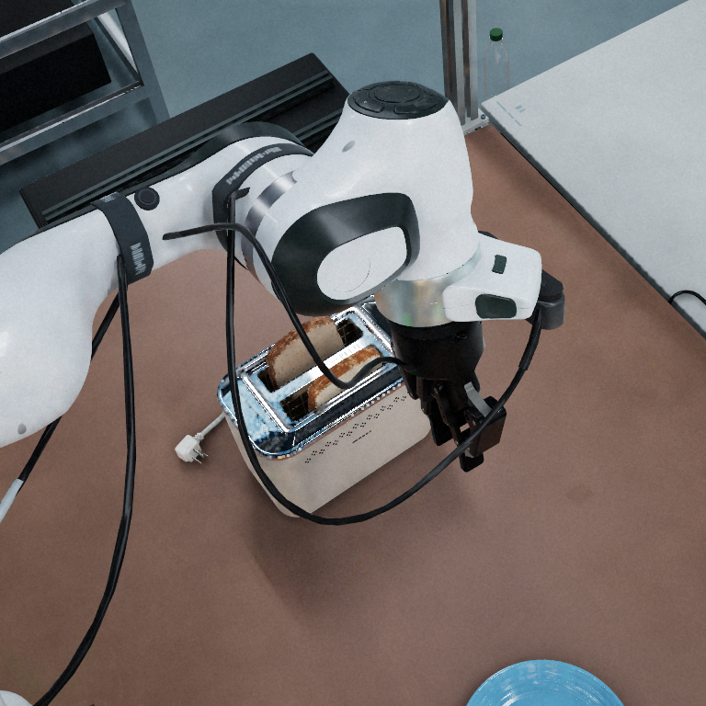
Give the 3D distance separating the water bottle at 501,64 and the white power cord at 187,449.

1.62 m

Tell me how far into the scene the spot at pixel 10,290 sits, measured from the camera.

0.67 m

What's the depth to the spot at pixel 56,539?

1.45 m

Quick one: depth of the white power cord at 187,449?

1.47 m

